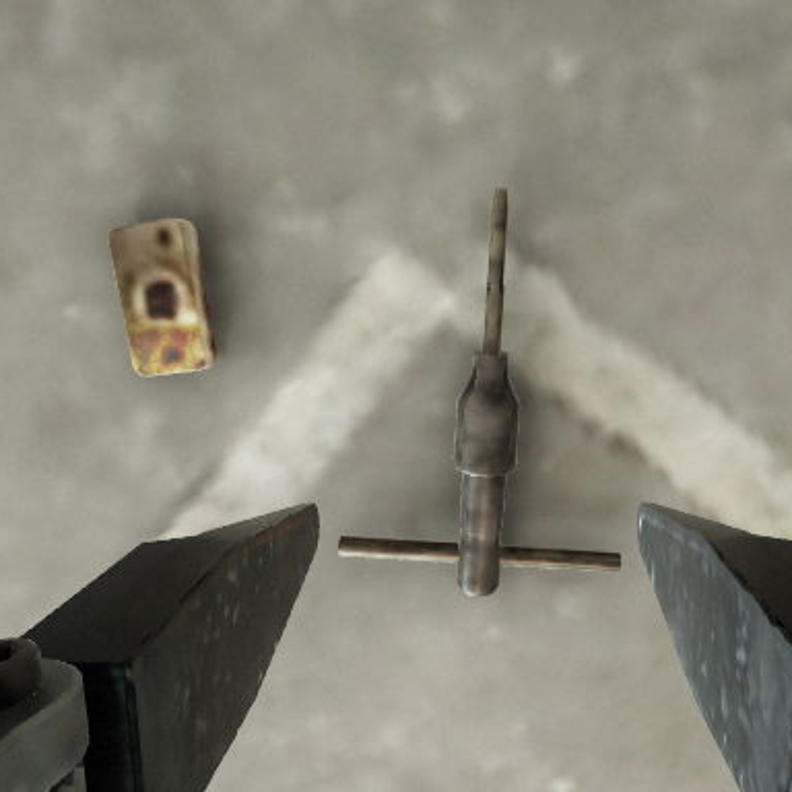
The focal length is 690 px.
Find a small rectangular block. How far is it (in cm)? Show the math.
Position in the image: (182, 343)
Opposite edges: (148, 220), (179, 372)
Size in the image = √((179 − 148)² + (372 − 220)²) = 155 px
Real size ≈ 3.9 cm
Distance = focal length × real size ÷ size in the image = 690 × 3.9 ÷ 155 = 17.4 cm
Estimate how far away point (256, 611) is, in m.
0.084
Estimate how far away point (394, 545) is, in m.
0.191
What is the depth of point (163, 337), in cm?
18.2
